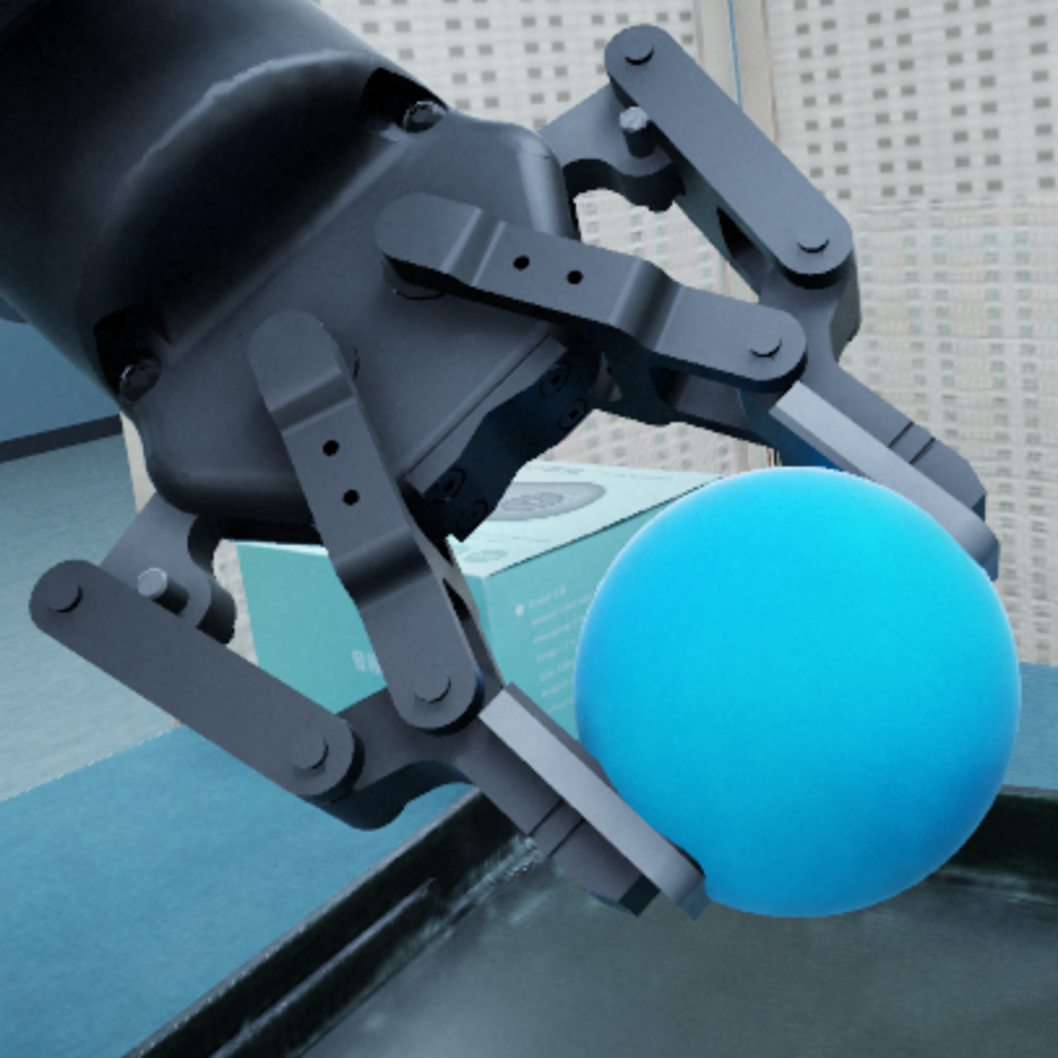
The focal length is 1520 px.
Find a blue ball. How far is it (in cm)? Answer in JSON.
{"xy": [835, 751], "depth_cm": 18.7}
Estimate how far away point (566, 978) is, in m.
0.485
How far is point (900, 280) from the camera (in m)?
1.042
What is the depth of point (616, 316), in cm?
22.5
